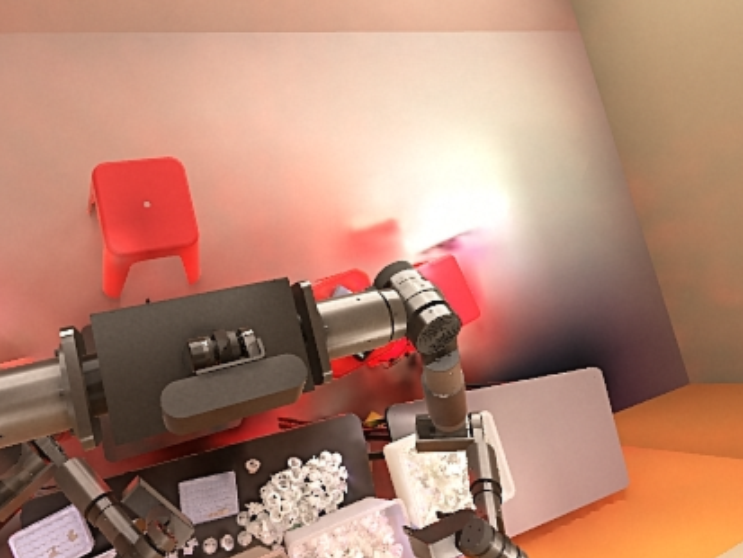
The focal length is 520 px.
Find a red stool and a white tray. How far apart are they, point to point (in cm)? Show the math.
Red stool: pixel (164, 224), depth: about 157.7 cm
White tray: pixel (200, 503), depth: about 120.9 cm
Gap in the image plane: about 72.3 cm
Depth gap = 157.7 - 120.9 = 36.8 cm
Total distance = sqrt(gap in the image plane^2 + depth gap^2) = sqrt(72.3^2 + 36.8^2) = 81.1 cm
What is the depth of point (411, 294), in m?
0.896
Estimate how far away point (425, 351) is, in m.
0.901
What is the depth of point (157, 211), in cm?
157.6
